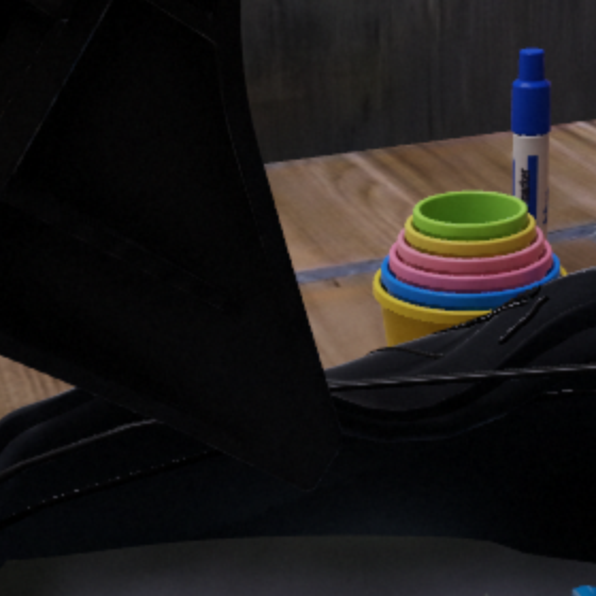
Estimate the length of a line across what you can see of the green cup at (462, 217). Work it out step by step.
Actual size ~ 4.9 cm
Endpoints: (412, 217), (527, 217)
Apparent size = 527 - 412 = 115 px
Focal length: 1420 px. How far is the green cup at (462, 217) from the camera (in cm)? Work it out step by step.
Depth = focal length * actual size / apparent size = 1420 * 4.9 / 115 = 60.5 cm
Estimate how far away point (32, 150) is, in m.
0.235
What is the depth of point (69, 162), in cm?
23.6
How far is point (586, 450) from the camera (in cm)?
45.3
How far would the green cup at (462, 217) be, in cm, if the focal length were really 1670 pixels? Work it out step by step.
Depth = focal length * actual size / apparent size = 1670 * 4.9 / 115 = 71.2 cm
